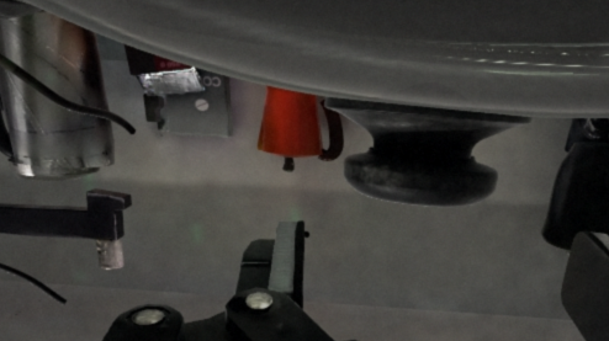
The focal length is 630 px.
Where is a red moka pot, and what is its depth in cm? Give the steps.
Position in the image: (298, 116)
Edge pixels: (260, 125), (343, 139)
Apparent span = sqrt((343 - 260)^2 + (139 - 125)^2) = 84 px
Real span ≈ 12.9 cm
Depth = focal length * real span / apparent span = 630 * 12.9 / 84 = 96.8 cm
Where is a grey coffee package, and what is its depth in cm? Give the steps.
Position in the image: (213, 116)
Edge pixels: (166, 103), (230, 103)
Apparent span = 230 - 166 = 64 px
Real span ≈ 10.3 cm
Depth = focal length * real span / apparent span = 630 * 10.3 / 64 = 101.4 cm
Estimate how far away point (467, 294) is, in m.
1.123
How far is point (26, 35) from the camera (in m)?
0.778
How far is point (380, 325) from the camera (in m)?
1.037
